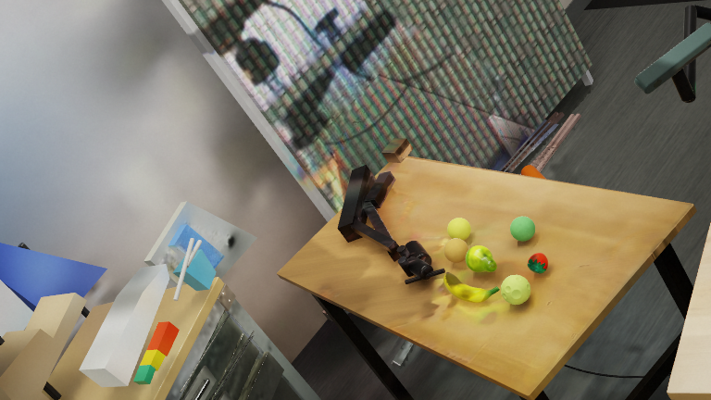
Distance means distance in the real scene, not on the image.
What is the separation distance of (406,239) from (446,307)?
35.4 cm

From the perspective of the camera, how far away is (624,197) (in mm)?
2303

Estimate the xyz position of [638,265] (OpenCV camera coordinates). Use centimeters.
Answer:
(60.1, 13.9, 211.1)

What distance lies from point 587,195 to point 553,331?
0.43m

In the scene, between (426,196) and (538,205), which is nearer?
(538,205)

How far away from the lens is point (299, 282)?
279.1cm

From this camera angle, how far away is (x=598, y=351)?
3021mm

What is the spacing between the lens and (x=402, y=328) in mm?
2386

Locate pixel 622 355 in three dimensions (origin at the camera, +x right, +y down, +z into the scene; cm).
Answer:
(79.5, 46.2, 295.9)

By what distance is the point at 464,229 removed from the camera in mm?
2481

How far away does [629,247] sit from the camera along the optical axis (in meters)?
2.17

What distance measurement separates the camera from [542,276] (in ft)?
7.38

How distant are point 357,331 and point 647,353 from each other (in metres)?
0.85

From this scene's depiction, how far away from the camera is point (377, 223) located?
2.75m

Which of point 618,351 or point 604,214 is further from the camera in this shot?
point 618,351

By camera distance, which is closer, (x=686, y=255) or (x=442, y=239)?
(x=442, y=239)

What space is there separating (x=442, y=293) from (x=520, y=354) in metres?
0.34
